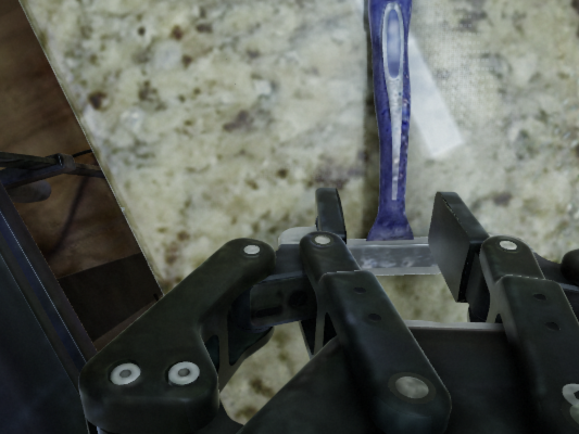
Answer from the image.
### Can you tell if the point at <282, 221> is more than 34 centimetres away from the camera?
no

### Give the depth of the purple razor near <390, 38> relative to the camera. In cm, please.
Roughly 18.6 centimetres from the viewpoint.

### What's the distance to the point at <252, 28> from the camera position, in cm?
I'd estimate 20.1 centimetres.

